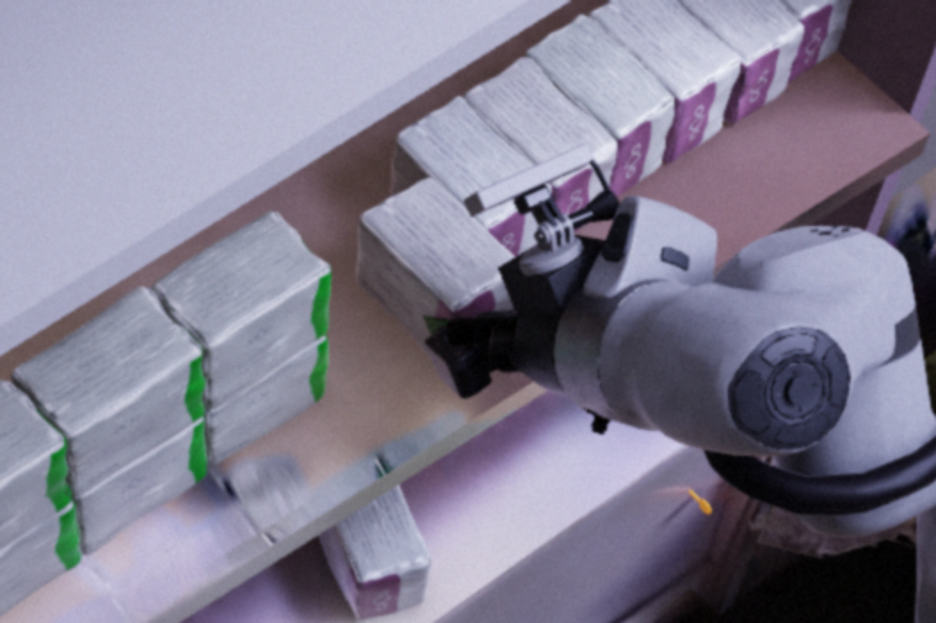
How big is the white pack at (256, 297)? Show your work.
Real size ~ 9.2 cm
Opposite edges: (194, 339), (316, 258)
Apparent size = sqrt((316 - 194)**2 + (339 - 258)**2) = 146 px
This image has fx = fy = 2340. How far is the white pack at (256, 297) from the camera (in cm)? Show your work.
Depth = focal length * real size / apparent size = 2340 * 9.2 / 146 = 147.5 cm
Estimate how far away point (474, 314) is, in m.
1.519
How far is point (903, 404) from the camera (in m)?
1.329
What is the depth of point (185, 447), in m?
1.458
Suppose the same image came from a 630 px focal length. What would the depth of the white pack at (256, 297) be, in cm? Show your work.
Depth = focal length * real size / apparent size = 630 * 9.2 / 146 = 39.7 cm
